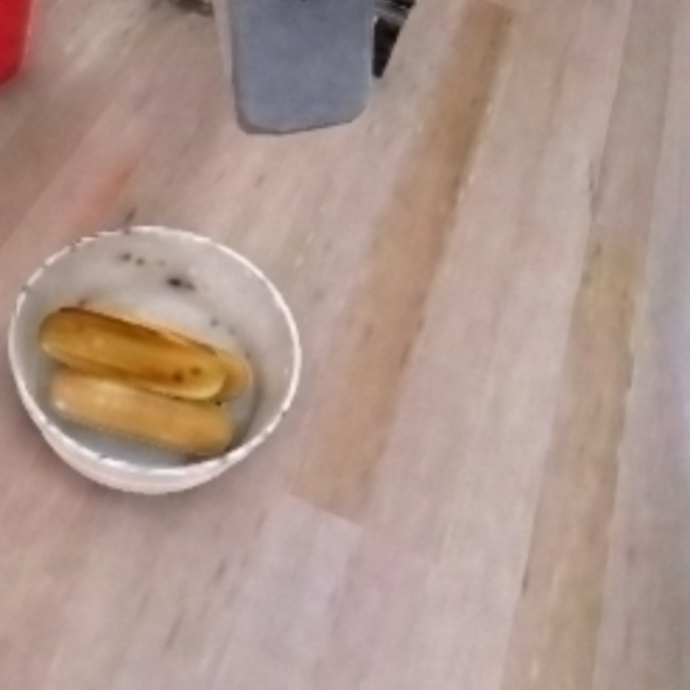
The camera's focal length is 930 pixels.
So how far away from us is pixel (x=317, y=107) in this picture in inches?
9.3in
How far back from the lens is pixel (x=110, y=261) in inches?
14.9in
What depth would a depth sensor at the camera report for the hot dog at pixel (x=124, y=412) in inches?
13.9in
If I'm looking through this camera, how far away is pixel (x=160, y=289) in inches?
15.6in
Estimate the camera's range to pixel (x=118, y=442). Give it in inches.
14.4in
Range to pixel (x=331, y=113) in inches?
9.4in
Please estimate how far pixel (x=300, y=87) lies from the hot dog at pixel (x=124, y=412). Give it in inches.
6.7in
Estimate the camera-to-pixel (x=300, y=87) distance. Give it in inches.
9.0in
